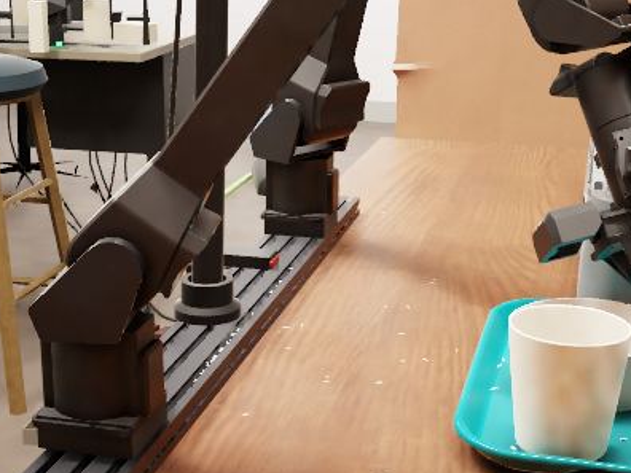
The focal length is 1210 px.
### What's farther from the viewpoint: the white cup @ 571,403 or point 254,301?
point 254,301

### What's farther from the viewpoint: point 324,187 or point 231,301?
point 324,187

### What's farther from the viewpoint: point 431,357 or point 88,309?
point 431,357

